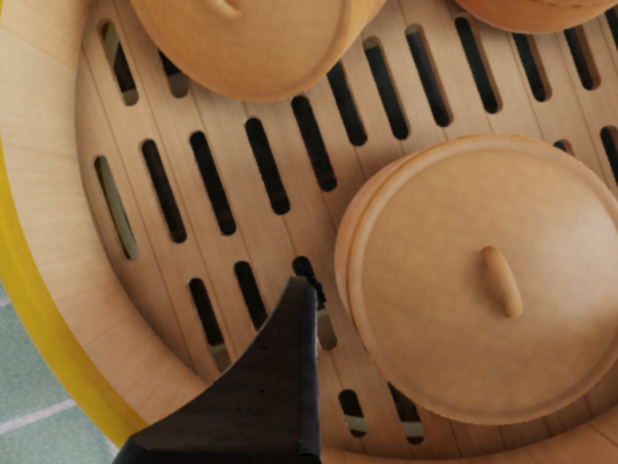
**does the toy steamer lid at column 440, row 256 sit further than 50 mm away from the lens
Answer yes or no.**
Yes.

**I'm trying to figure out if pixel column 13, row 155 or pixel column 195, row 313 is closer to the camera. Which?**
Pixel column 13, row 155.

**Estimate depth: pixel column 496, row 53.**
Around 157 mm.

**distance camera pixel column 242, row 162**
Around 157 mm.

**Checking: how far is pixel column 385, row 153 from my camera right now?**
Around 158 mm.

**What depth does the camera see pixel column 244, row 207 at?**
Around 158 mm.

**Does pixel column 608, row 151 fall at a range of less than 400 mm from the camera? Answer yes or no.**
Yes.

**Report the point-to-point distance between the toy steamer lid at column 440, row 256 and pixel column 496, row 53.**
Around 77 mm.

